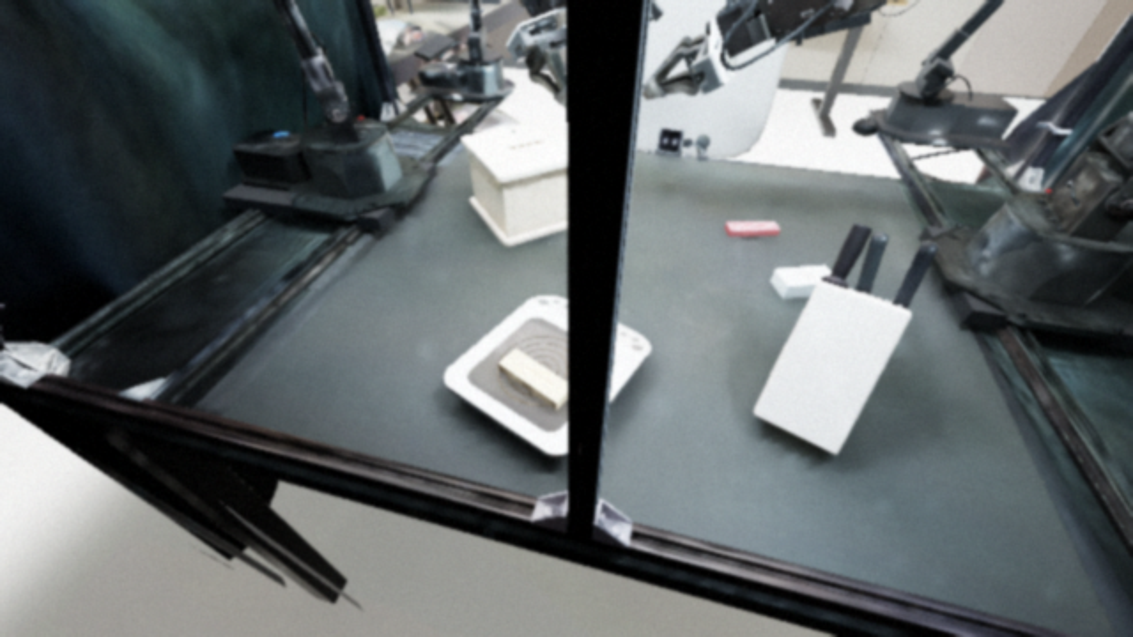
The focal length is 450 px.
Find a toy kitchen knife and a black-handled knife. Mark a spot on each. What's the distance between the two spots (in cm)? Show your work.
Toy kitchen knife: at (875, 243), depth: about 37.6 cm
Black-handled knife: at (921, 264), depth: about 35.7 cm
Difference across the image: about 3.1 cm
Depth difference = 37.6 - 35.7 = 1.9 cm
Distance = sqrt(difference across the image^2 + depth difference^2) = sqrt(3.1^2 + 1.9^2) = 3.6 cm
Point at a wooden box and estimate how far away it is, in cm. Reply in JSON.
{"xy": [537, 193], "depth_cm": 63.2}
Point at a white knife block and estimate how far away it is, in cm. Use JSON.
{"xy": [836, 356], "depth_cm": 38.5}
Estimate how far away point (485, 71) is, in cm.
102.9
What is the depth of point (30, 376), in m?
0.454
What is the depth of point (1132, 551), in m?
0.354
